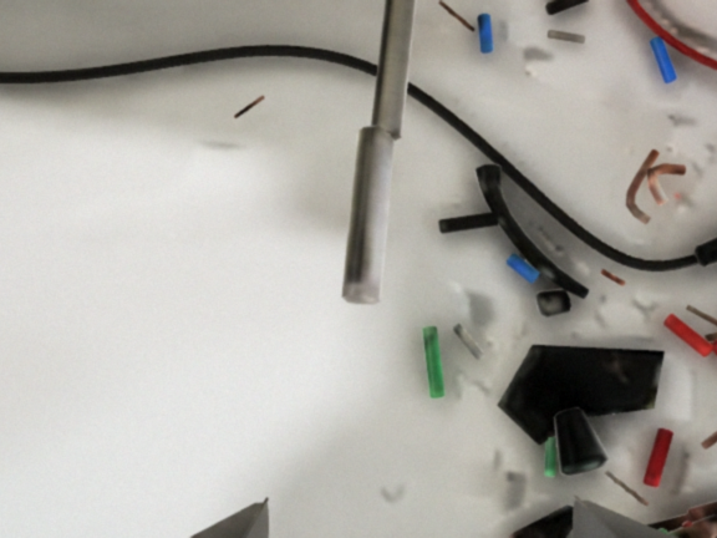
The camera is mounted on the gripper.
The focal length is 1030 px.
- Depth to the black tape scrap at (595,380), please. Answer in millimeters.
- 281 mm
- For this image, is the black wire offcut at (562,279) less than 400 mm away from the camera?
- yep
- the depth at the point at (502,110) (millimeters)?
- 304 mm
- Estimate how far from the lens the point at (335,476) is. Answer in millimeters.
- 275 mm
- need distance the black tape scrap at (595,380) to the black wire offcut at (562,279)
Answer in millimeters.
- 29 mm
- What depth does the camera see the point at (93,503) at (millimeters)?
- 269 mm
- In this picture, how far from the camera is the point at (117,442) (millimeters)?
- 273 mm
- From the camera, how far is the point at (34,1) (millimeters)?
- 301 mm
